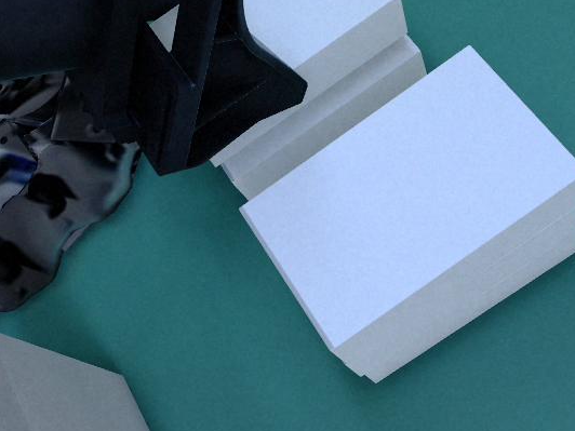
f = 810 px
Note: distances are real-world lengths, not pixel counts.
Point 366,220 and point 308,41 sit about 4 inches from each other.
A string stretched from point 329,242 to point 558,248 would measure 4 inches.
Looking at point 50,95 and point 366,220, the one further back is point 50,95.
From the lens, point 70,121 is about 18 inches away.
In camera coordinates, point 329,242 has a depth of 12 inches.
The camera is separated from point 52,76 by 19 inches.
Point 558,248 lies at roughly 14 inches from the camera.
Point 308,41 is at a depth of 14 inches.
